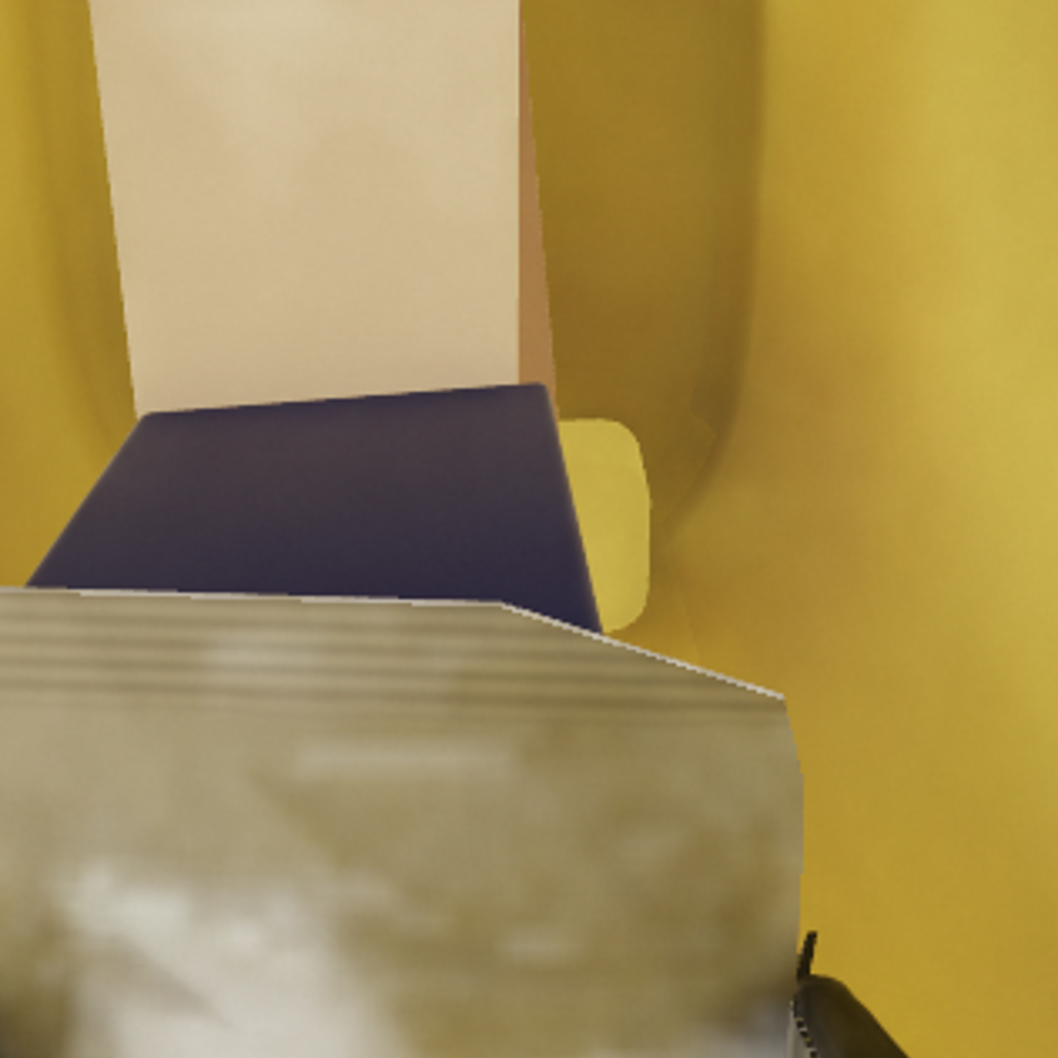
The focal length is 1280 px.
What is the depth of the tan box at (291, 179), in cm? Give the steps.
Physical size ≈ 5.7 cm
Opposite edges: (111, 195), (518, 159)
Apparent size = √((518 − 111)² + (195 − 159)²) = 409 px
Distance from the camera = focal length × physical size ÷ apparent size = 1280 × 5.7 ÷ 409 = 17.8 cm
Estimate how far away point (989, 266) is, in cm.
17.7
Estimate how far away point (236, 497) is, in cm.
15.5
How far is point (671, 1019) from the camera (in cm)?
8.8
